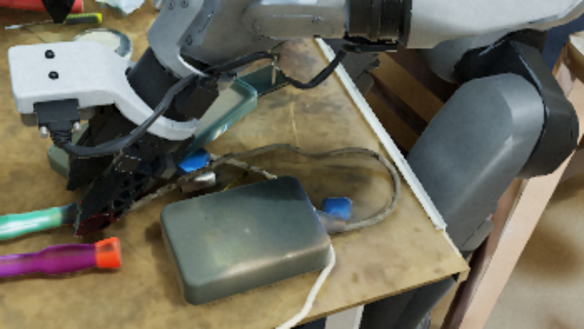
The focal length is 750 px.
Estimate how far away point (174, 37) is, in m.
0.439
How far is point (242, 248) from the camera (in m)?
0.499
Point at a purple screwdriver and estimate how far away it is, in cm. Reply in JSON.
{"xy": [64, 256], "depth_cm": 49.4}
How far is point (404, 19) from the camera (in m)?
0.398
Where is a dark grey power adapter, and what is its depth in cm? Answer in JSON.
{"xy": [229, 241], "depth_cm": 50.2}
